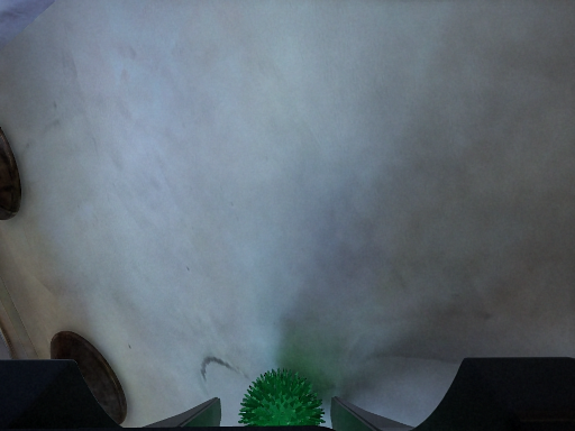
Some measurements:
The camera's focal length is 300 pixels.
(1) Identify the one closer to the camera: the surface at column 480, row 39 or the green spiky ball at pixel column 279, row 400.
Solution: Looks like the surface at column 480, row 39.
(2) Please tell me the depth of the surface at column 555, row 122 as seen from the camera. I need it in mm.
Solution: 83 millimetres, roughly.
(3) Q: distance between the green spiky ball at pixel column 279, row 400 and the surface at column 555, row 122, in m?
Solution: Around 0.141 metres, point to point.
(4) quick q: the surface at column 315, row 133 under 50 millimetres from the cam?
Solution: No
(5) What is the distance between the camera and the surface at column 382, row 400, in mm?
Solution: About 134 millimetres.
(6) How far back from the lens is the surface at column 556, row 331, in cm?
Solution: Roughly 9.7 centimetres.
